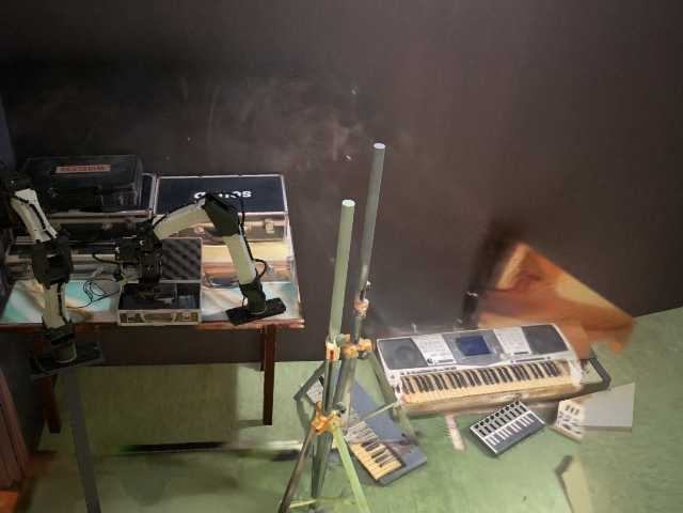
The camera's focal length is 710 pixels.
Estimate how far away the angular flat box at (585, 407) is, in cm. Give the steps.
True size ~ 36.1 cm
Endpoints: (558, 407), (633, 407)
Size in pixels = 633 - 558 = 75 px
Depth = focal length * true size / size in pixels = 710 * 36.1 / 75 = 341.7 cm
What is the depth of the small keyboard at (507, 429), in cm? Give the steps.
True size ~ 16.5 cm
Endpoints: (496, 411), (517, 444)
Size in pixels = sqrt((517 - 496)**2 + (444 - 411)**2) = 39 px
Depth = focal length * true size / size in pixels = 710 * 16.5 / 39 = 300.4 cm
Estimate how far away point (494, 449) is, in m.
2.958
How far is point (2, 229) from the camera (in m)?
2.076
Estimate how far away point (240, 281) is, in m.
2.291
